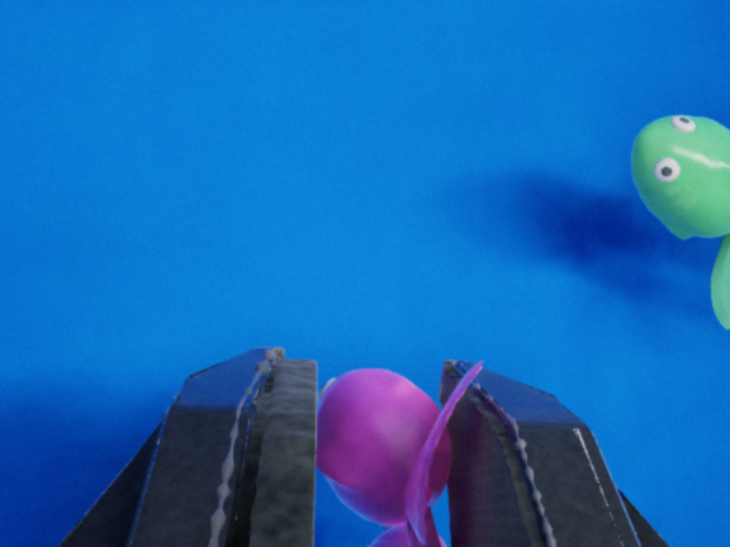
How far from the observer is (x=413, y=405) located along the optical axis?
0.304 ft

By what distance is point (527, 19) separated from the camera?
153 millimetres

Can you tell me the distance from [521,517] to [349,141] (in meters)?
0.090

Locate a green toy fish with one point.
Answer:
(688,167)

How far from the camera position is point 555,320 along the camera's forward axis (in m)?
0.147

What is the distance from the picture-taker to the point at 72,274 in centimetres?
13.2

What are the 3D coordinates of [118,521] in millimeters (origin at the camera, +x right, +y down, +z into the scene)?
(-20, 20, 68)

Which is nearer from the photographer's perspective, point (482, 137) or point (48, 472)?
point (48, 472)

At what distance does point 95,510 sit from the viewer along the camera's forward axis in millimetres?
69

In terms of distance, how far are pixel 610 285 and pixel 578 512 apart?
0.092 m

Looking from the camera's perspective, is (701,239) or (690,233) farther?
(701,239)

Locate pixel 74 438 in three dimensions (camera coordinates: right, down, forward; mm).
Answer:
(-45, 25, 129)

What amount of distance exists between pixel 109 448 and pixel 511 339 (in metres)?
0.069

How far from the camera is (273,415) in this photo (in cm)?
7.3

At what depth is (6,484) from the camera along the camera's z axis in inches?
4.97

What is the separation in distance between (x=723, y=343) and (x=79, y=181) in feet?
0.382

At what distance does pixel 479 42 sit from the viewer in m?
0.150

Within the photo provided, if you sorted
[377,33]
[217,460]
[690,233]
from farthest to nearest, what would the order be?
[377,33] > [690,233] > [217,460]
